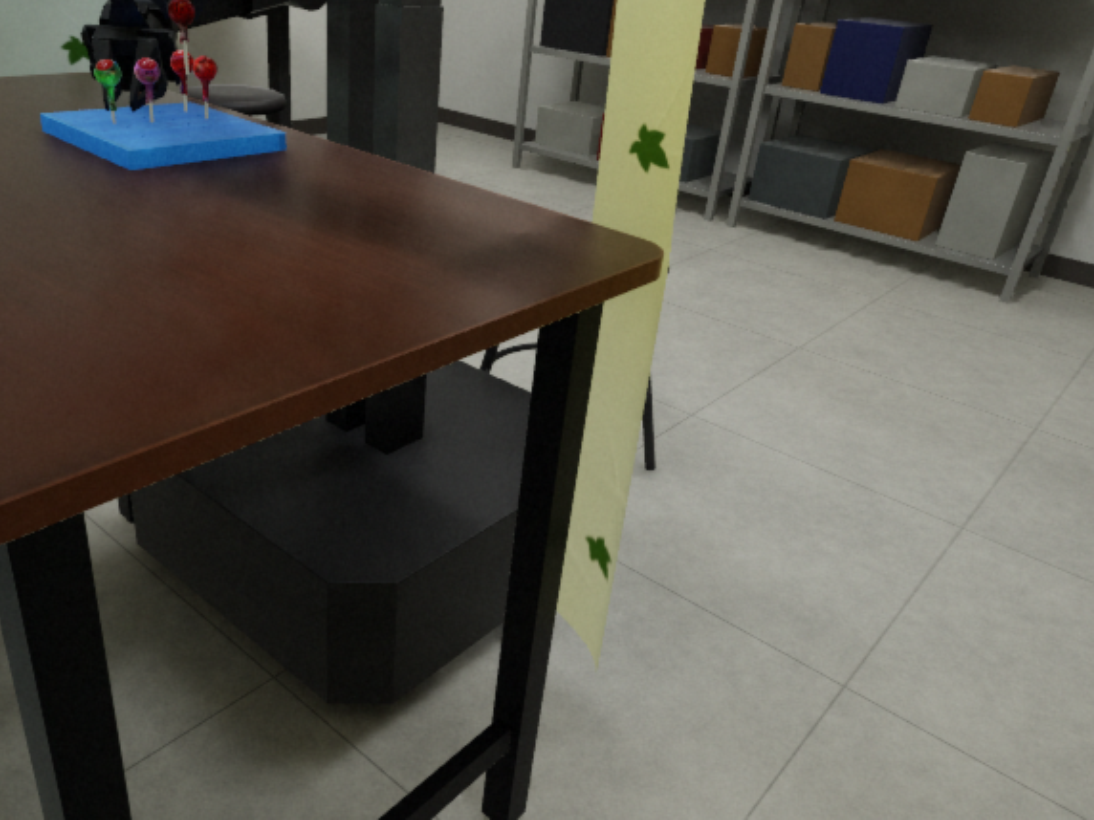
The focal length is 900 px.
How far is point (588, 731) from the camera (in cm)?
124.2
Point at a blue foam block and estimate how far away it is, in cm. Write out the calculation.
Position in the image: (171, 130)
Edges: (67, 143), (269, 127)
Size in the image = sqrt((269 - 67)^2 + (143 - 127)^2) = 203 px
Real size ≈ 20.7 cm
Depth = focal length * real size / size in the image = 900 * 20.7 / 203 = 91.8 cm
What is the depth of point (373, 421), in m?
1.38
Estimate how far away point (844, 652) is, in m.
1.42
